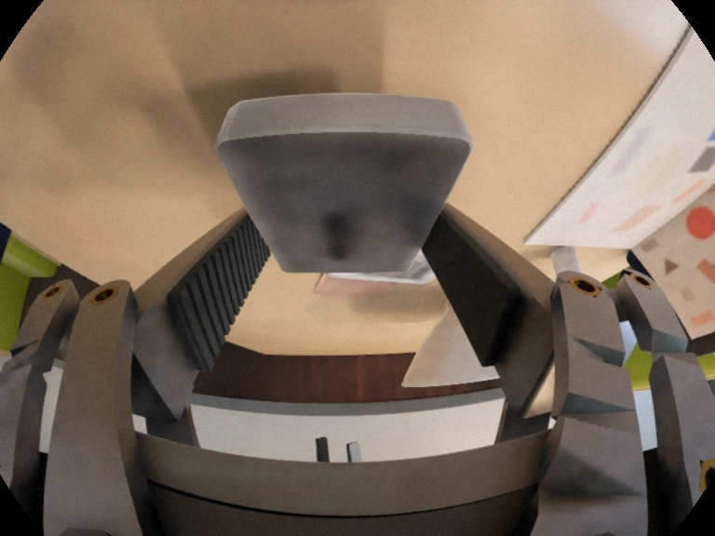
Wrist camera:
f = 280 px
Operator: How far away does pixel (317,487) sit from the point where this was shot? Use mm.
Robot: 18mm.
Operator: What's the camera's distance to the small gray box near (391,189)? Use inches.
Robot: 2.9in.
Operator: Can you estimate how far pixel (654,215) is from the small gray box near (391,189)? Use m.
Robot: 0.239m.
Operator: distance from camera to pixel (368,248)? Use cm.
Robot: 10.9cm.
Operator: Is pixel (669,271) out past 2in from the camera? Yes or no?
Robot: Yes.
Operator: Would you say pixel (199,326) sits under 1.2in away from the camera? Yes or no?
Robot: No.
